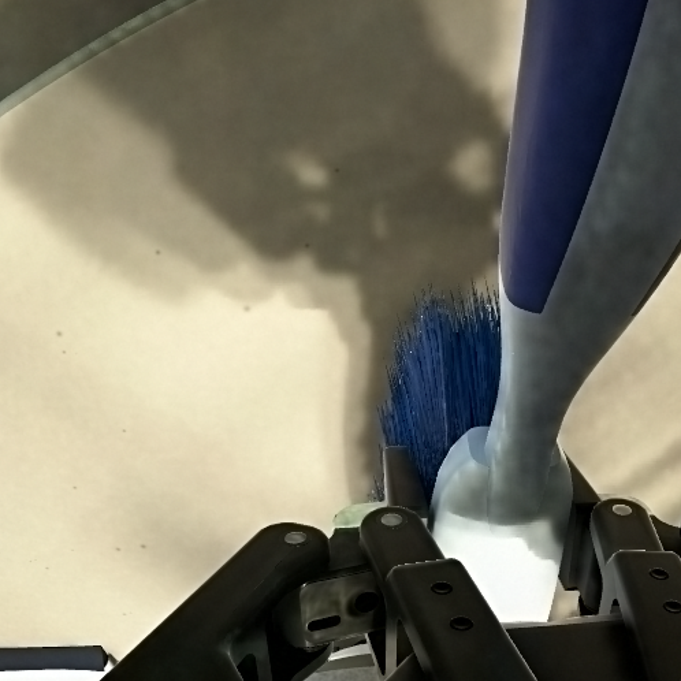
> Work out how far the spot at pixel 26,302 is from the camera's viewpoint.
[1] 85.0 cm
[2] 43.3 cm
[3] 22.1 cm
3
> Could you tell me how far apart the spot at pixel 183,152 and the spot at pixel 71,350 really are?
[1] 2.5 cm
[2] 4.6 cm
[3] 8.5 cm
3
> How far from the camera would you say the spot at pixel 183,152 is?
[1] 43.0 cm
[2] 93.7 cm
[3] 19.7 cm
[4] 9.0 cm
3
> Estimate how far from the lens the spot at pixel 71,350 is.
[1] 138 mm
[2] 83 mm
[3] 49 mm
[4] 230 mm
4
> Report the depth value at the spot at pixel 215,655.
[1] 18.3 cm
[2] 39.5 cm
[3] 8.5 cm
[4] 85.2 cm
3
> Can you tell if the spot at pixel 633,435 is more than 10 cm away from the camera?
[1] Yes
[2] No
1
